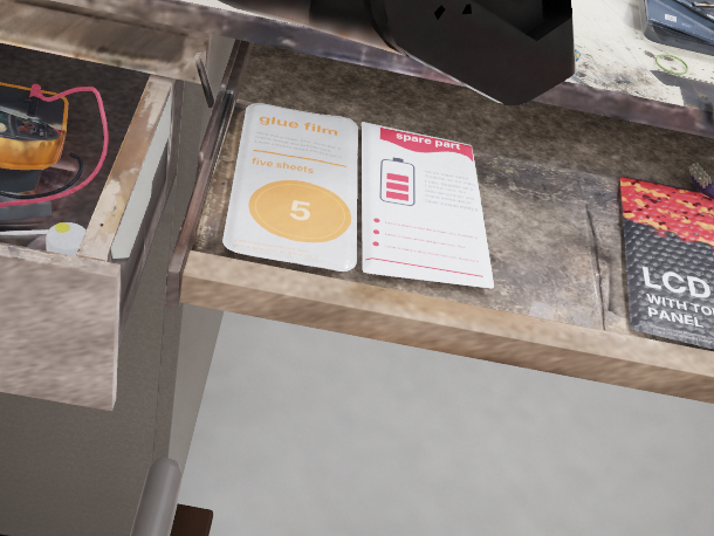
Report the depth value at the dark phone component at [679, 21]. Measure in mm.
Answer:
826
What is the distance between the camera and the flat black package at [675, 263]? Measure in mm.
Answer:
752
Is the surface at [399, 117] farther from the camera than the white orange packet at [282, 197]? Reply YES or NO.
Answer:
YES
